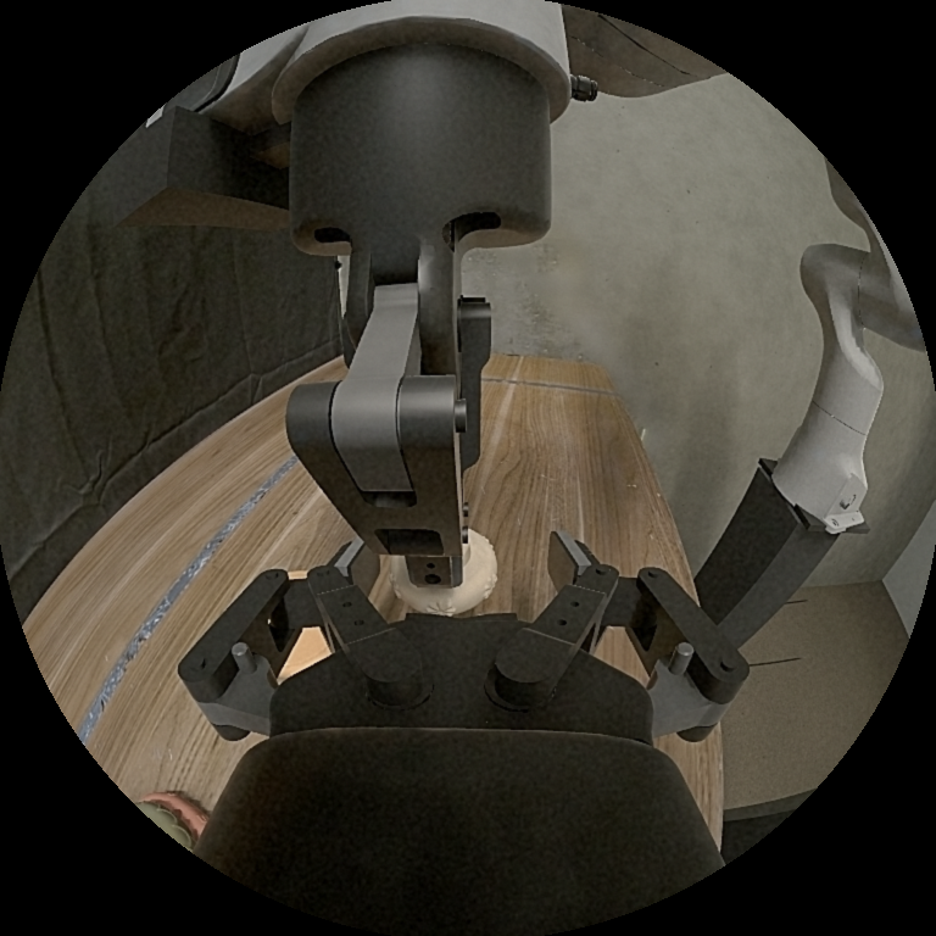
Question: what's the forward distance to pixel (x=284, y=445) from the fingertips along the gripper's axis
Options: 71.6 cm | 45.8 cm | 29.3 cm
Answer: 29.3 cm

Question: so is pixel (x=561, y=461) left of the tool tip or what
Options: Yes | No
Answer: No

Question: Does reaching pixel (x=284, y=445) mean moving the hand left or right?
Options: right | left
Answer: left

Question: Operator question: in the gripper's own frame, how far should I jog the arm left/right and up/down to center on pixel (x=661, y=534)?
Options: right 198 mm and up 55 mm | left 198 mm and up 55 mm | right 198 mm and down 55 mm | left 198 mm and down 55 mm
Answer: right 198 mm and down 55 mm

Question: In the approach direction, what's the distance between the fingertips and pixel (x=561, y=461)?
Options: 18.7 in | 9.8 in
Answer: 9.8 in

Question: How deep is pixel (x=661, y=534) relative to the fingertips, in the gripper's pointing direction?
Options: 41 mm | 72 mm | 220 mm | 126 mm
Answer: 126 mm

